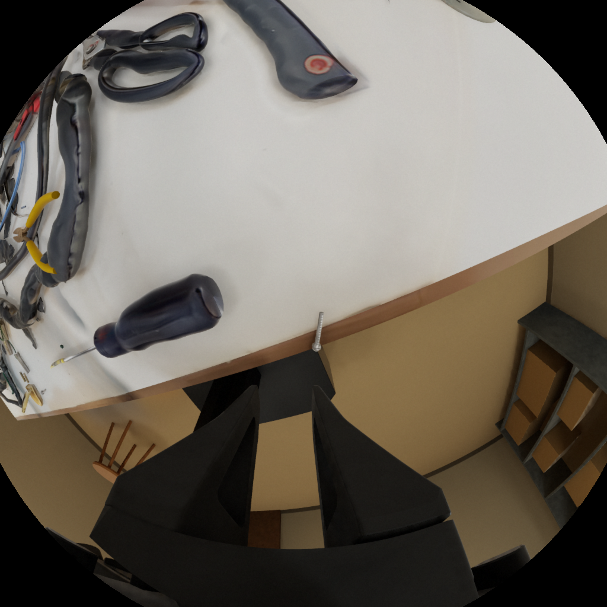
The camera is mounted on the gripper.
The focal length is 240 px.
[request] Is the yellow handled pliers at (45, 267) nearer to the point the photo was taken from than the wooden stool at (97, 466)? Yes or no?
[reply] Yes.
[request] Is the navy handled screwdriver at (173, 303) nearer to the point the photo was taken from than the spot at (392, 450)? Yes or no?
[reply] Yes.
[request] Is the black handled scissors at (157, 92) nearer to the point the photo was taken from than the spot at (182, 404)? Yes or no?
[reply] Yes.
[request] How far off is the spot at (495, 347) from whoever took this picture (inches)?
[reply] 46.1 in.
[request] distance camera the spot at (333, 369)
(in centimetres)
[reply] 115.1 cm.
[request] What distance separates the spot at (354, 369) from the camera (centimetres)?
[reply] 115.7 cm.
